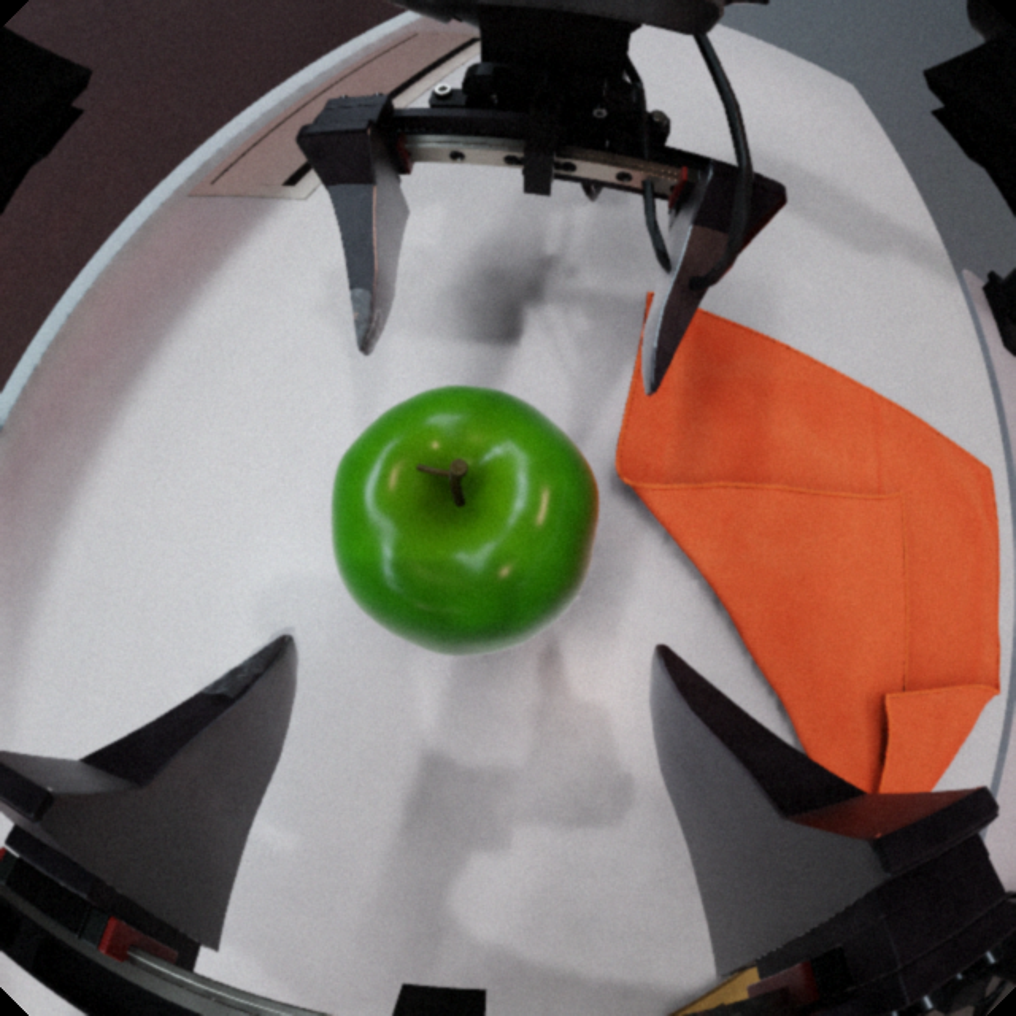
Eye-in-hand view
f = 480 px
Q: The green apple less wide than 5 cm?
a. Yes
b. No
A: b
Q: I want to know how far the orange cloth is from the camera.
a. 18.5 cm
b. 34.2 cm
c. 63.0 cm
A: a
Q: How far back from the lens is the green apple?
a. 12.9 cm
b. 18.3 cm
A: a
